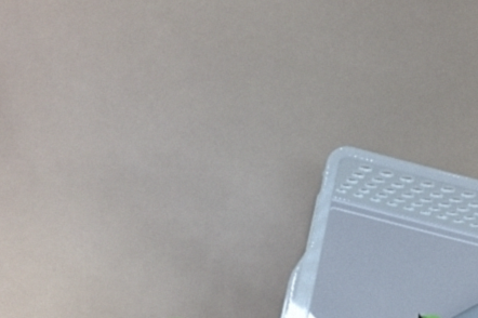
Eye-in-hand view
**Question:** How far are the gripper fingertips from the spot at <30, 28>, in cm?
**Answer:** 26.7 centimeters.

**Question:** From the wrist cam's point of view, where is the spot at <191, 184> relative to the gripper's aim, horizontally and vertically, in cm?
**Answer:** Left by 7.1 centimeters, then up by 2.0 centimeters.

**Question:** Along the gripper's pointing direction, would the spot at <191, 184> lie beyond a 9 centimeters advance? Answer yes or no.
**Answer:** Yes.

